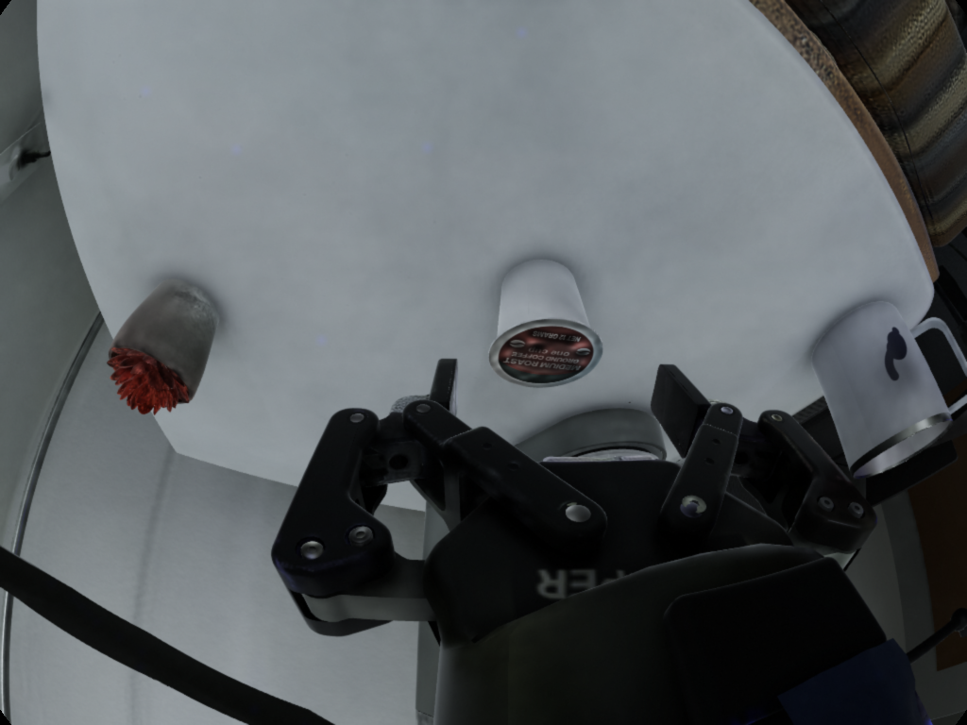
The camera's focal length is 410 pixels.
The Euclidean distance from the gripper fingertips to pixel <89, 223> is 27.4 centimetres.
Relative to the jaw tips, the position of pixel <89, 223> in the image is higher.
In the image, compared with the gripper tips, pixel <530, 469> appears lower.
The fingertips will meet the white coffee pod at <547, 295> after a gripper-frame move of 0.4 centimetres to the left, 2.9 centimetres up and 1.2 centimetres forward.
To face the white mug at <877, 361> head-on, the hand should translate 22.0 centimetres to the right and 0.2 centimetres up.
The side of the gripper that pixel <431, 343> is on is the left.
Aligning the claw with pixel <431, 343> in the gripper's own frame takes 6.3 centimetres to the left and 1.6 centimetres down.
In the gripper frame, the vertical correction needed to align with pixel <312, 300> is 1.7 centimetres up.
